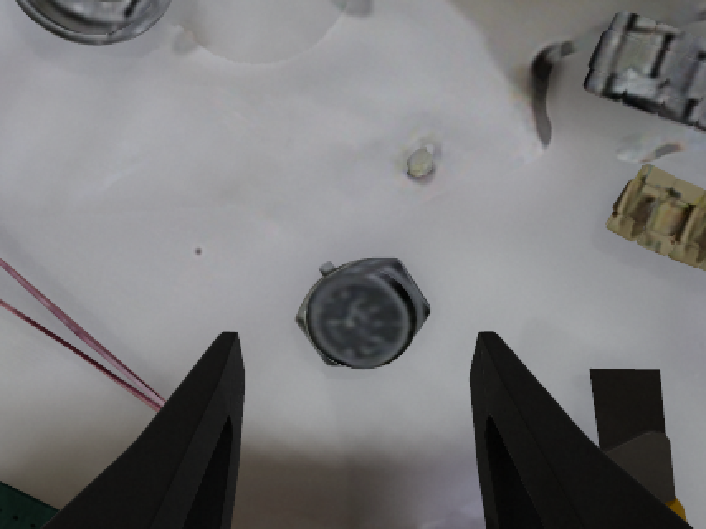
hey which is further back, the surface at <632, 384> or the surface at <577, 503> surface at <632, 384>
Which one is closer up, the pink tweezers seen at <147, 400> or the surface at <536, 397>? surface at <536, 397>
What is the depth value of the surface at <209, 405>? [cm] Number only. 8.9
